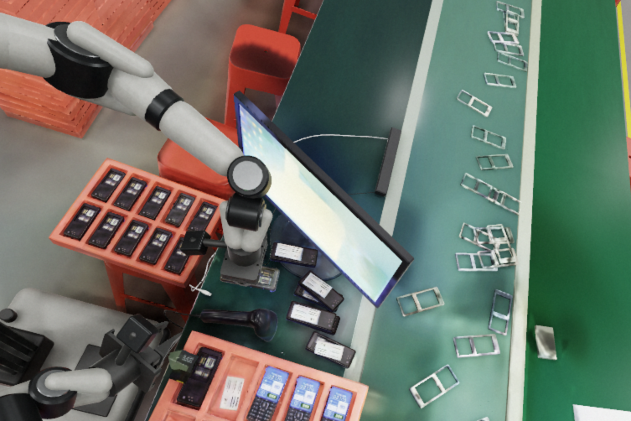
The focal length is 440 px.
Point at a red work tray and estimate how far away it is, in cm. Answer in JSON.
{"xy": [221, 398], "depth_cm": 88.3}
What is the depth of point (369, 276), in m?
0.96
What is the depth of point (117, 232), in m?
1.28
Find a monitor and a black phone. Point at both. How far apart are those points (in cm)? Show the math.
Monitor: at (356, 254), depth: about 93.8 cm
Black phone: at (199, 387), depth: about 87.0 cm
Offset across the image: about 40.3 cm
Depth offset = 93.8 - 87.0 = 6.8 cm
Straight-line distance = sqrt(offset across the image^2 + depth offset^2) = sqrt(40.3^2 + 6.8^2) = 40.9 cm
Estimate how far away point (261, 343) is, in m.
1.01
